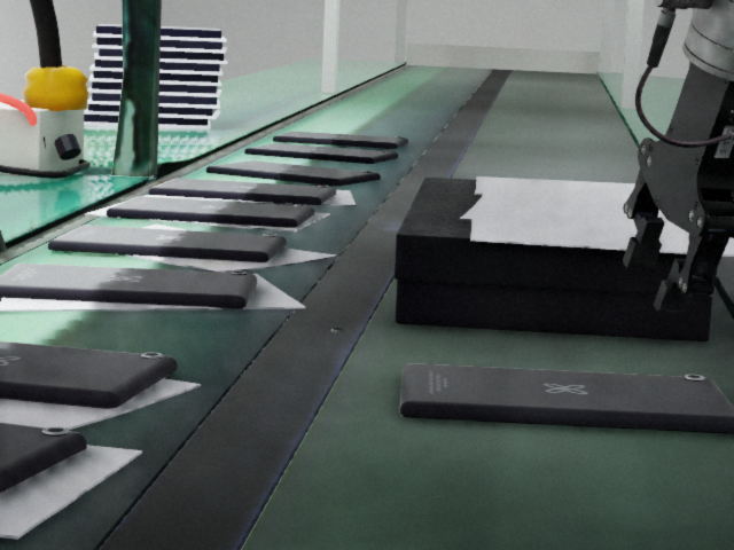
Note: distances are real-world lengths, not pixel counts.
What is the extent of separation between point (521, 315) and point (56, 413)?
43.9 centimetres

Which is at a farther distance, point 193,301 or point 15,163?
point 15,163

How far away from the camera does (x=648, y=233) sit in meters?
1.053

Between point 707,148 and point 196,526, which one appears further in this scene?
point 707,148

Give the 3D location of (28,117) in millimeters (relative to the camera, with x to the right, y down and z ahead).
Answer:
(-413, -192, 2140)

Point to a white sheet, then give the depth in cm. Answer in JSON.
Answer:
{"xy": [510, 232], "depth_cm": 135.9}

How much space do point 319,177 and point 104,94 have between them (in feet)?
2.499

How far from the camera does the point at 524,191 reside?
162.5 cm

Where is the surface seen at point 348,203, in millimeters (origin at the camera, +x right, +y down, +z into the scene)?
(-22, -85, 2076)

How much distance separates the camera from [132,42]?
7.159 ft

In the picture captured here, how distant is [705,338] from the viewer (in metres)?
1.332

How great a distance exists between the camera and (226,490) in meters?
0.891

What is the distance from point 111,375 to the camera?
3.559 feet

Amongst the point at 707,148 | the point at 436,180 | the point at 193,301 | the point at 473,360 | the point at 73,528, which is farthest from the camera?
the point at 436,180

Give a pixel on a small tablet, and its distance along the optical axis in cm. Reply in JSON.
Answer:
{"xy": [369, 142], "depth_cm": 284.2}

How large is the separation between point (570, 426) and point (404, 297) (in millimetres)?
315

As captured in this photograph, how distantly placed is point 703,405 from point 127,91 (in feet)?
4.117

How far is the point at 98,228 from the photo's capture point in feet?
5.623

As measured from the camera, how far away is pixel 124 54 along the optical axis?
2.186 metres
